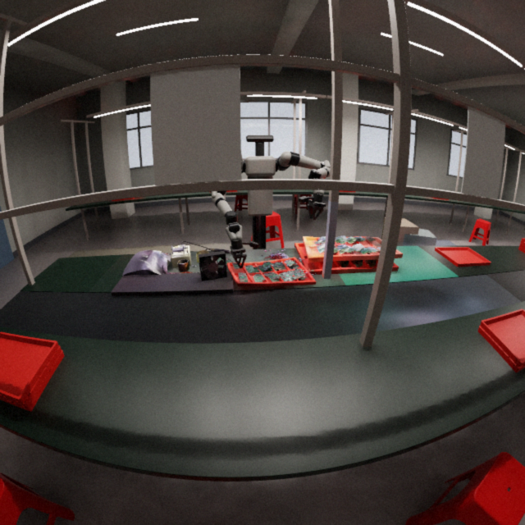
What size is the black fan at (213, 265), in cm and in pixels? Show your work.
True size ≈ 13.3 cm
Edge pixels: (199, 267), (226, 264)
Size in the image = √((226 - 199)² + (267 - 264)²) = 27 px
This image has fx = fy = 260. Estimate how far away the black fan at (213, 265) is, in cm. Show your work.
Distance = focal length × true size / size in the image = 260 × 13.3 / 27 = 128.1 cm
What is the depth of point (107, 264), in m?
1.485
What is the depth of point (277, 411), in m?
0.638
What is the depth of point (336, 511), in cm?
77.4
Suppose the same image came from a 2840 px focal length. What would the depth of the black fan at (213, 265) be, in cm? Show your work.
Distance = focal length × true size / size in the image = 2840 × 13.3 / 27 = 1399.0 cm
